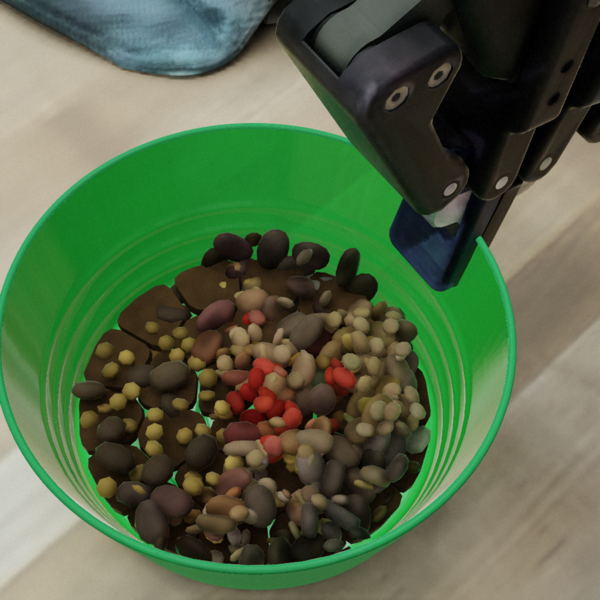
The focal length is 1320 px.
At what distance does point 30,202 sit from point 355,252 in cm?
9.8

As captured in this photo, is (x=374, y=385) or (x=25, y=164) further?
(x=25, y=164)

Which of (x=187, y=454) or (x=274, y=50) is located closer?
(x=187, y=454)

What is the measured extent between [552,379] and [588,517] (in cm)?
4.0

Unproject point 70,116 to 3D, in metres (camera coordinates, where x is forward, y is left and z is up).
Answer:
(0.396, 0.069, 0.055)

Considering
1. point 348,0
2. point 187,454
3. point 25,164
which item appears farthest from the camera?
point 25,164

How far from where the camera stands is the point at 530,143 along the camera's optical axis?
0.30m

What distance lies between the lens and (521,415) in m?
0.35

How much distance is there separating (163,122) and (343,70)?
0.544 ft

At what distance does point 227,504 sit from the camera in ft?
1.00

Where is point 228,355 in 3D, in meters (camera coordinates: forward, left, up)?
(0.340, 0.018, -0.014)

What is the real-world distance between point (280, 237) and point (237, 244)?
0.01 metres

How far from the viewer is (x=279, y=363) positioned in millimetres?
337

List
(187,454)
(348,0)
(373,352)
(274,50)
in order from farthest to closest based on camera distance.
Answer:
(274,50) → (373,352) → (187,454) → (348,0)

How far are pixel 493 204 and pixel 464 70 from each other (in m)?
0.04

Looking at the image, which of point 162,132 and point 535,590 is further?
point 162,132

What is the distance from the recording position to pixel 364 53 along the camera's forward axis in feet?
0.77

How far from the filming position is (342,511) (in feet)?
1.01

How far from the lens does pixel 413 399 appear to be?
330 millimetres

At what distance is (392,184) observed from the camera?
281mm

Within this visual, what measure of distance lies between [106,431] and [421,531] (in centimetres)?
8.2

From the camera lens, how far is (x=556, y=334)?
36.3cm

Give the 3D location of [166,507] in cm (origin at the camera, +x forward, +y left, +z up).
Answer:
(30.6, 3.1, -4.8)
